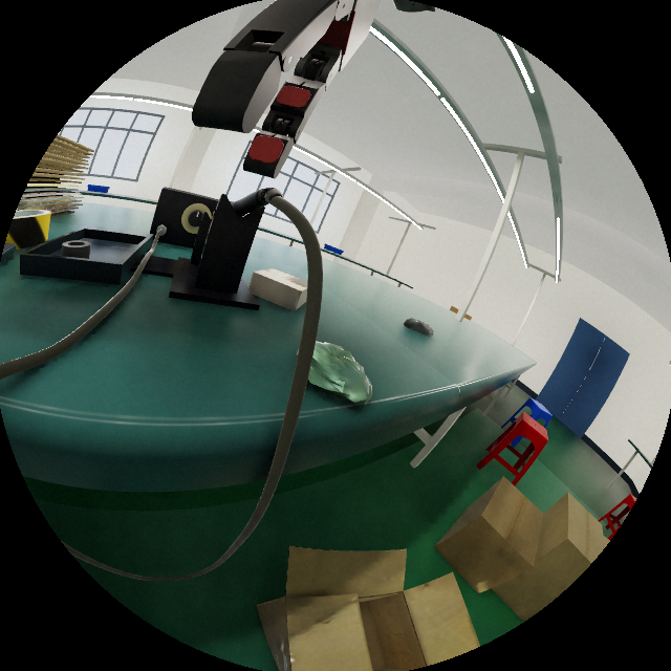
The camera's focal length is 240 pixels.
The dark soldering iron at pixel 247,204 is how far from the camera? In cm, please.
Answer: 13.2 centimetres
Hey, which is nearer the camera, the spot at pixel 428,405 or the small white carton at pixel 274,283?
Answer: The spot at pixel 428,405
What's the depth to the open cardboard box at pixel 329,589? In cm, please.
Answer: 31.3 centimetres
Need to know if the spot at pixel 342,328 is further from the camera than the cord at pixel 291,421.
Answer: Yes
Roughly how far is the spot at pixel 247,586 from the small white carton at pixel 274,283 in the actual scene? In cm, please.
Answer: 79.9 centimetres
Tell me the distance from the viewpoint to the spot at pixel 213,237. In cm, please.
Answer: 15.3 centimetres
